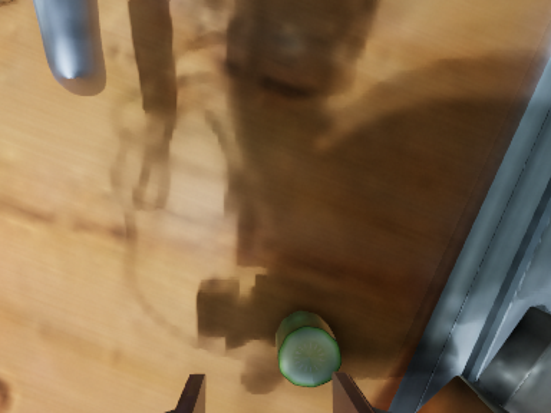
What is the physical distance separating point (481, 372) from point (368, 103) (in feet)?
0.61

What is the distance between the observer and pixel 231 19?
0.556 feet

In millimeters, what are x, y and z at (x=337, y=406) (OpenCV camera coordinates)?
(26, 85, 127)

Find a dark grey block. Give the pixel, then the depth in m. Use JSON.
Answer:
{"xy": [527, 353], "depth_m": 0.183}

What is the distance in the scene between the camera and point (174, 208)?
6.84 inches

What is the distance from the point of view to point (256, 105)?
0.569ft

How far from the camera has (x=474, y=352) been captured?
21.0 centimetres

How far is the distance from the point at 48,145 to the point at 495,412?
0.968 ft

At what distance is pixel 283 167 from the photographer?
0.581 feet

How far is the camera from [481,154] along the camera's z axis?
0.607 ft

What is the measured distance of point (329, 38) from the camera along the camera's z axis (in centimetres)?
17.4

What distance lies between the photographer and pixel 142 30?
0.544ft

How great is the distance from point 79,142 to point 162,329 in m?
0.13

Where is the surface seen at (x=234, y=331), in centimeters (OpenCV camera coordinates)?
(-2.7, 7.9, 18.1)

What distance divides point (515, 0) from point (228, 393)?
0.29 meters
